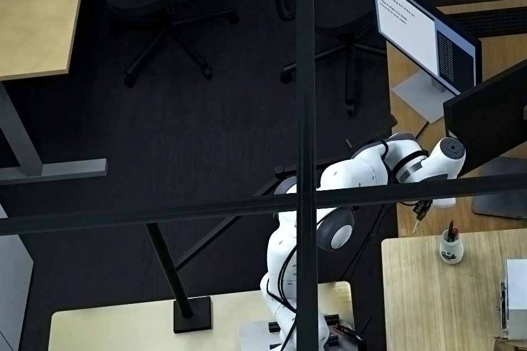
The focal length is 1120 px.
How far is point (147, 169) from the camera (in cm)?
486.8
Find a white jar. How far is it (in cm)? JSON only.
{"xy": [448, 255], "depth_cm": 327.7}
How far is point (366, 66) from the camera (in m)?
5.002
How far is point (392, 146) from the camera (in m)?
2.882
